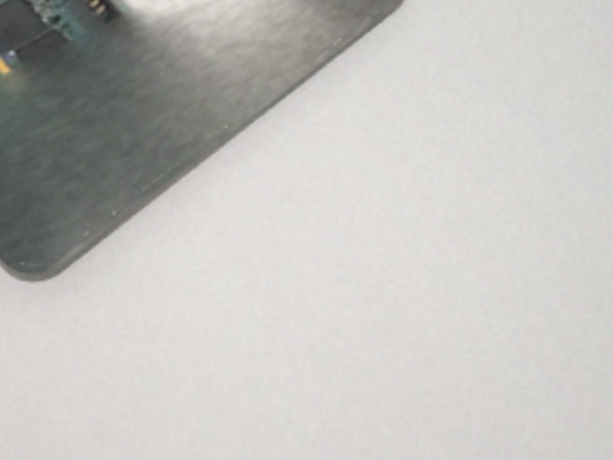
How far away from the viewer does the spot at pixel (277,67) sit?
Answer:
Estimated at 23.1cm.
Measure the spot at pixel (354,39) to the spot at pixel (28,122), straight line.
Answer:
Estimated: 9.5cm.
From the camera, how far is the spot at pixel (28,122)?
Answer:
Its depth is about 20.6cm.
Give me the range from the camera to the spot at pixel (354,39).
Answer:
24.1cm.
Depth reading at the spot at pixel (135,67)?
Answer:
About 21.9cm.
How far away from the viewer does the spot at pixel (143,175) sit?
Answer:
Somewhere near 20.9cm.
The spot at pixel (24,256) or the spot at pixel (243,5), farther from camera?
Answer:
the spot at pixel (243,5)
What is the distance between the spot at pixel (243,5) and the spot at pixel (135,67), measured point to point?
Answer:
Around 3.9cm.
